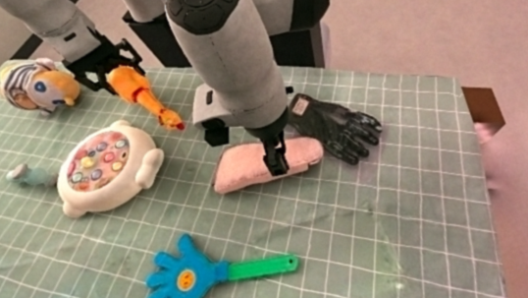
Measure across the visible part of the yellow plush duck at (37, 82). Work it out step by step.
Real size ≈ 14.2 cm
Edge pixels: (32, 63), (46, 115)
Size in pixels = √((46 - 32)² + (115 - 63)²) = 54 px
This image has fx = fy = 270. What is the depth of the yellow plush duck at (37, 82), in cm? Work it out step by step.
Depth = focal length × real size / size in pixels = 270 × 14.2 / 54 = 71.0 cm
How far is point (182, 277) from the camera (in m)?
0.469
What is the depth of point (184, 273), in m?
0.472
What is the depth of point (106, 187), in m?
0.547
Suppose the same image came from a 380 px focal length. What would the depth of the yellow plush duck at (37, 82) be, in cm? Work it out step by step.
Depth = focal length × real size / size in pixels = 380 × 14.2 / 54 = 99.9 cm
